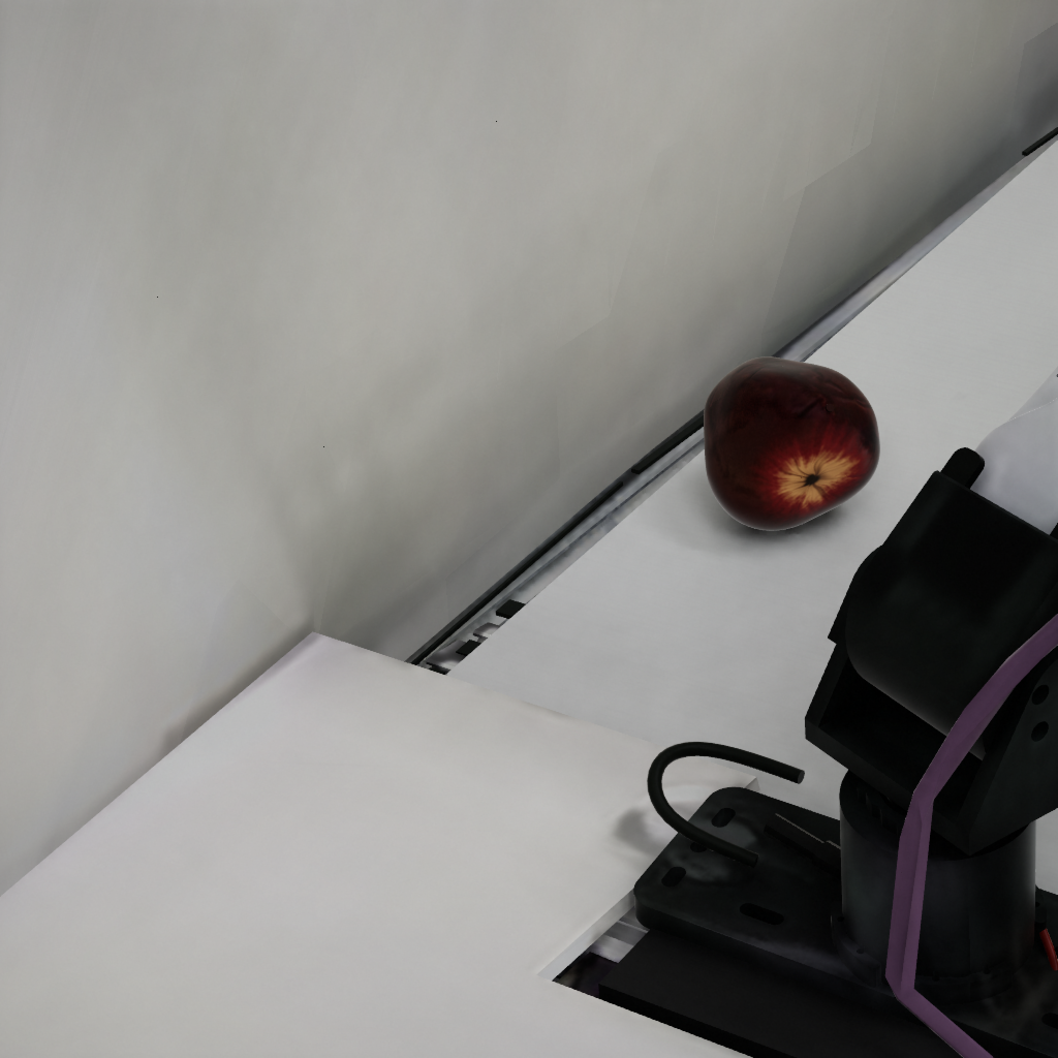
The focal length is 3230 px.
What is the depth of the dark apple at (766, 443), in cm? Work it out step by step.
True size ≈ 7.1 cm
Edges: (704, 443), (880, 443)
Size in the image = 880 - 704 = 176 px
Distance from the camera = focal length × true size / size in the image = 3230 × 7.1 / 176 = 130.3 cm
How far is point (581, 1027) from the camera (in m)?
1.04
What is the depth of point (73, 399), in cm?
108.4
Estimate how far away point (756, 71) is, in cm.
146.2
